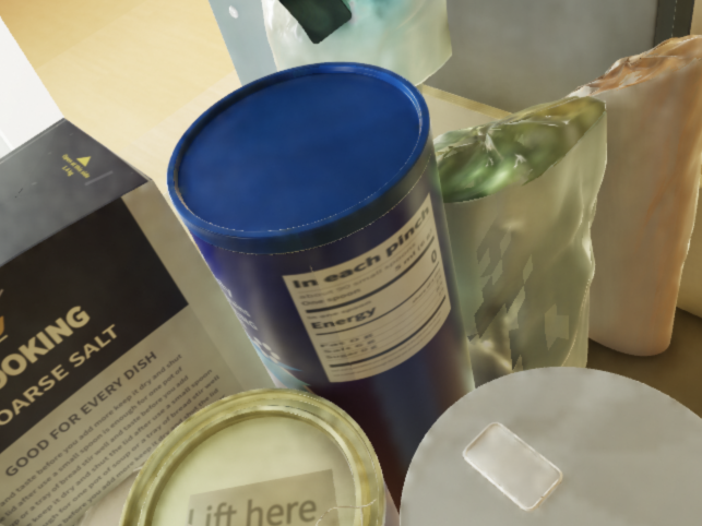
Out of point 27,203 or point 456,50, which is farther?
point 456,50

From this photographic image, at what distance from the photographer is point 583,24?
31.1 centimetres

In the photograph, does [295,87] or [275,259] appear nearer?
[275,259]

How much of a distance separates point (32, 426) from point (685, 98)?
0.833ft

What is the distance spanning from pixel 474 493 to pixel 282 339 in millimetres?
66

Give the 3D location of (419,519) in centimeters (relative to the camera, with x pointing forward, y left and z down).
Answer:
(17.0, -1.7, 6.3)

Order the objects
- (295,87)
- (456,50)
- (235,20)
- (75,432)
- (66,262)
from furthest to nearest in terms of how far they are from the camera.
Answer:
1. (235,20)
2. (456,50)
3. (75,432)
4. (66,262)
5. (295,87)

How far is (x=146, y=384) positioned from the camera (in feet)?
0.900

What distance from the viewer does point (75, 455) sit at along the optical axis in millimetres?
265

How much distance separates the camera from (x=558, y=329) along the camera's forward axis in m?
0.272

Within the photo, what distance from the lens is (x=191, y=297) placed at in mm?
270

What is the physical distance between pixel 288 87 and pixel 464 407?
107mm

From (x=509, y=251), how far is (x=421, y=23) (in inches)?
4.85

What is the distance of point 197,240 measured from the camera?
181 millimetres

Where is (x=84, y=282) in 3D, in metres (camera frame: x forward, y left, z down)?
(0.236, 0.092, 0.007)

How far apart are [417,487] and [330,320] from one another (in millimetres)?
48

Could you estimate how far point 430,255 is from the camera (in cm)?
19.1

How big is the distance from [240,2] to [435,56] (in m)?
0.261

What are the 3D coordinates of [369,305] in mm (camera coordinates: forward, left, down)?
(184, -5, 11)

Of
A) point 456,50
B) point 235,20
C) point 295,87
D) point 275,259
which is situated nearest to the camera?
point 275,259

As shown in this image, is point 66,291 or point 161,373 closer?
point 66,291

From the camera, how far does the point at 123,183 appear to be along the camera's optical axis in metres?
0.234

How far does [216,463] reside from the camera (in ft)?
0.677
